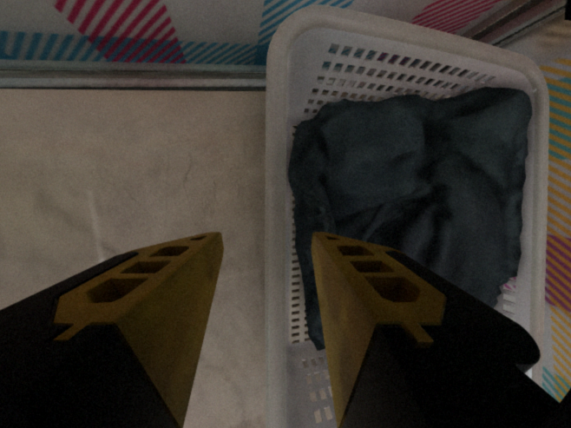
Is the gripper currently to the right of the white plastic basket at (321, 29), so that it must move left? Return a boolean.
false
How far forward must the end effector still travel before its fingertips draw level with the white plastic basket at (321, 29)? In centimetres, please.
About 8.5 centimetres, forward only.
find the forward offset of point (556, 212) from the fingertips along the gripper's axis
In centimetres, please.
That'd be 11.2 centimetres.
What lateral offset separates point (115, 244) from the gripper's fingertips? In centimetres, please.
I'd say 15.5 centimetres left.
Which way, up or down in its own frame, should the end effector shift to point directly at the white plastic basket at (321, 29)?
It's up in the gripper's frame.
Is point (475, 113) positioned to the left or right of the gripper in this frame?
The answer is right.
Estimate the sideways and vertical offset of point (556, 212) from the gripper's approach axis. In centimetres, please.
Move the gripper 32.5 centimetres right and 5.3 centimetres down.
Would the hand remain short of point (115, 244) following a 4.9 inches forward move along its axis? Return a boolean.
false
